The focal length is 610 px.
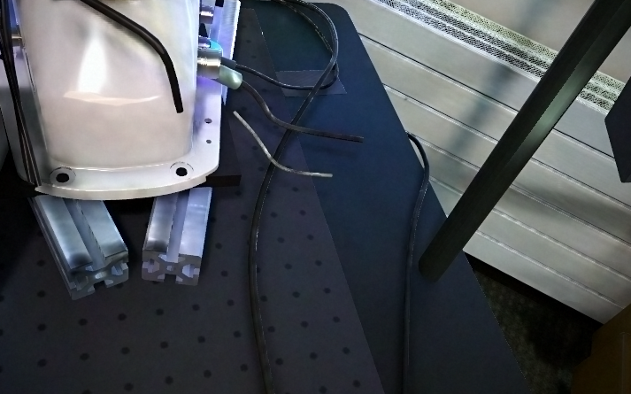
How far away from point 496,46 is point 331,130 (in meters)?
0.548

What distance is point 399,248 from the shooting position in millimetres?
539

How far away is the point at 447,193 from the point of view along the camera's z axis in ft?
4.056

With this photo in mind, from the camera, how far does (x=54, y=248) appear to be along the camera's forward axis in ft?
1.359

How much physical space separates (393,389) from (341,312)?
0.224ft

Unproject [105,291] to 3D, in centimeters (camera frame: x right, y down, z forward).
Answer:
(-14.8, 6.7, 43.2)

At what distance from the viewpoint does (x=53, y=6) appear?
394 millimetres

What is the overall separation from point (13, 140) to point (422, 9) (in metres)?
0.804

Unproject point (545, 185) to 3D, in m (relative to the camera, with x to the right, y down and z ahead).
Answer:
(0.424, -0.021, 1.122)

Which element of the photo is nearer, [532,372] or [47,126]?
[47,126]

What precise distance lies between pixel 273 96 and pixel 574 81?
31.5 centimetres

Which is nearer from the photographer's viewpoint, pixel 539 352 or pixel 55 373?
pixel 55 373

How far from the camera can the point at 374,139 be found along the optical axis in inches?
24.45

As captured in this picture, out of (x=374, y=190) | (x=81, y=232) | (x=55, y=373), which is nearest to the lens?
(x=55, y=373)

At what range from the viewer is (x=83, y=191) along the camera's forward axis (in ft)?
1.360

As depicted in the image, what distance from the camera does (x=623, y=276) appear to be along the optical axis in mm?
1183

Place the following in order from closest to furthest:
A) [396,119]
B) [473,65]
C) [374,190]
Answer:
[374,190], [396,119], [473,65]

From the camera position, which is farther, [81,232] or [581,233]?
[581,233]

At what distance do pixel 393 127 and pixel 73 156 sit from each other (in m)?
0.335

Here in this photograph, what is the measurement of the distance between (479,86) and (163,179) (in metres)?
0.751

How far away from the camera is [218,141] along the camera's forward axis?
0.471m

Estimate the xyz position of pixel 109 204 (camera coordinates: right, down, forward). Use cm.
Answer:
(-16.1, 0.6, 47.8)

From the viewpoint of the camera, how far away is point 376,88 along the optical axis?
0.673 metres
